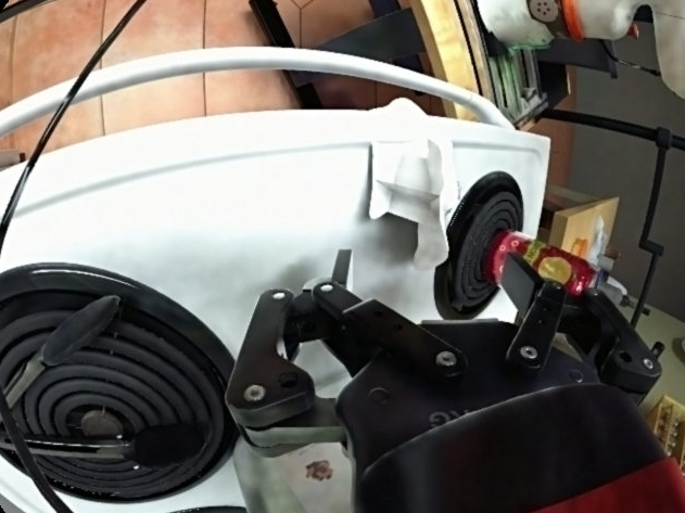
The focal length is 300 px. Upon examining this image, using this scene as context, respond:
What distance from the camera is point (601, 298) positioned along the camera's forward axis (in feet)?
0.31

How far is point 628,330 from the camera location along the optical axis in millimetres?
73

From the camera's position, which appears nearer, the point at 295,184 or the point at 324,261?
the point at 295,184

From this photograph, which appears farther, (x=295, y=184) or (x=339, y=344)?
(x=295, y=184)

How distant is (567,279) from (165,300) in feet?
1.04

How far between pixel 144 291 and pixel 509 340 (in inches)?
6.81

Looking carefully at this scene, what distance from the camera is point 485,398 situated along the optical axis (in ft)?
0.21

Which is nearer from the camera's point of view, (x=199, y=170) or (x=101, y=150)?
(x=101, y=150)

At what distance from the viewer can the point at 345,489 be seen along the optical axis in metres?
0.15

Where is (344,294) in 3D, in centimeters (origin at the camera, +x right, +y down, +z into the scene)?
(0.1, 1.4, 11.0)

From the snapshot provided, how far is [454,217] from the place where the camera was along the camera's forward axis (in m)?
0.27

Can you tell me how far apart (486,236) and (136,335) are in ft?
1.04

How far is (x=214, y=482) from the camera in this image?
0.22 meters

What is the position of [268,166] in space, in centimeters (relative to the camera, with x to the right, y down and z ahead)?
(-4.2, -5.0, 16.0)

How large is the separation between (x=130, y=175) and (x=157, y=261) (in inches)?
1.94

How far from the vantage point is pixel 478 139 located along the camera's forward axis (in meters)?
0.24

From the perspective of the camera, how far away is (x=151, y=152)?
0.388ft
